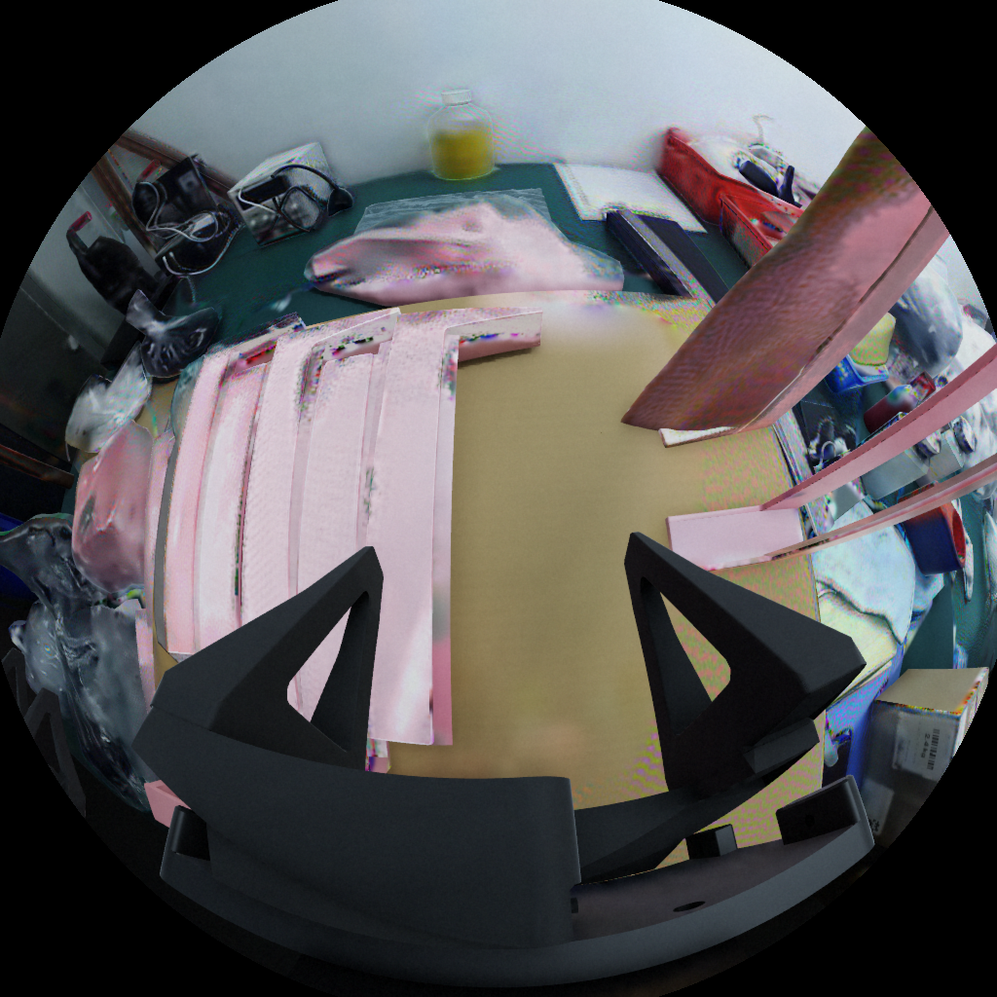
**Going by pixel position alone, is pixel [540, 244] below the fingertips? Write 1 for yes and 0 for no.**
0.

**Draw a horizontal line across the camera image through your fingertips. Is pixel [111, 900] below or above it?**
Below.

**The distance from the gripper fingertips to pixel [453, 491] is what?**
13 centimetres.

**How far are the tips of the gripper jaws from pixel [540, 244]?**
42 centimetres.

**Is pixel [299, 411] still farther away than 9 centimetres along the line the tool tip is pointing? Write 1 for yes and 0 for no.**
1

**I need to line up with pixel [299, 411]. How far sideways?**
14 centimetres left.

